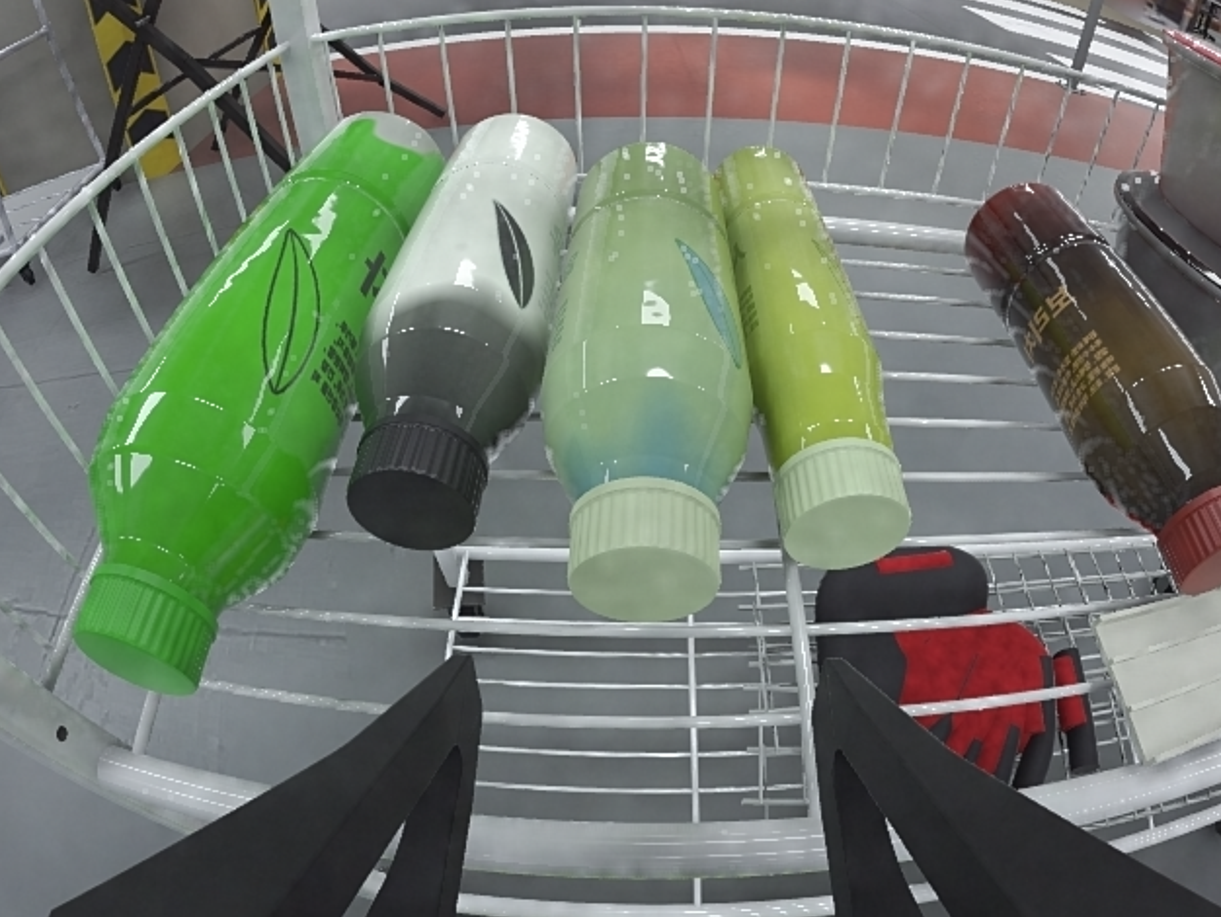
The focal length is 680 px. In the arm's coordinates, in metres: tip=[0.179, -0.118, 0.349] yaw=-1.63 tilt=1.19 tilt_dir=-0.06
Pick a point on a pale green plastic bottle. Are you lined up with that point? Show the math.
Pale green plastic bottle: at (666, 237)
Spot straight below the gripper: (639, 890)
Error right in the picture ≈ 0.004 m
Error up in the picture ≈ 0.118 m
Picture right, in the arm's axes = (cos(yaw), sin(yaw)) = (cos(-1.63), sin(-1.63)) = (-0.059, -0.998)
Picture up, in the arm's axes = (-sin(yaw), cos(yaw)) = (0.998, -0.059)
Move = error right × picture right + error up × picture up = 0.004 × (-0.059, -0.998) + 0.118 × (0.998, -0.059) = (0.118, -0.011) m
Target = tip + move = (0.179, -0.118) + (0.118, -0.011) = (0.297, -0.129) m
Length of the move = √(0.118² + (-0.011)²) = 0.119 m
Lined up (within 0.02 m)? 0.119 ≥ 0.02, so no
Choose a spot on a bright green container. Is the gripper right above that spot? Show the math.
Bright green container: at (221, 422)
Spot straight below the gripper: (639, 890)
Error right in the picture ≈ -0.091 m
Error up in the picture ≈ 0.045 m
Picture right, in the arm's axes = (cos(yaw), sin(yaw)) = (cos(-1.63), sin(-1.63)) = (-0.059, -0.998)
Picture up, in the arm's axes = (-sin(yaw), cos(yaw)) = (0.998, -0.059)
Move = error right × picture right + error up × picture up = -0.091 × (-0.059, -0.998) + 0.045 × (0.998, -0.059) = (0.050, 0.088) m
Target = tip + move = (0.179, -0.118) + (0.050, 0.088) = (0.229, -0.030) m
Length of the move = √(0.050² + 0.088²) = 0.101 m
Lined up (within 0.02 m)? 0.101 ≥ 0.02, so no
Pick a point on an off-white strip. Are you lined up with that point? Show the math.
Off-white strip: at (1163, 650)
Spot straight below the gripper: (639, 890)
Error right in the picture ≈ 0.139 m
Error up in the picture ≈ 0.013 m
Picture right, in the arm's axes = (cos(yaw), sin(yaw)) = (cos(-1.63), sin(-1.63)) = (-0.059, -0.998)
Picture up, in the arm's axes = (-sin(yaw), cos(yaw)) = (0.998, -0.059)
Move = error right × picture right + error up × picture up = 0.139 × (-0.059, -0.998) + 0.013 × (0.998, -0.059) = (0.005, -0.139) m
Target = tip + move = (0.179, -0.118) + (0.005, -0.139) = (0.184, -0.257) m
Length of the move = √(0.005² + (-0.139)²) = 0.139 m
Lined up (within 0.02 m)? 0.139 ≥ 0.02, so no
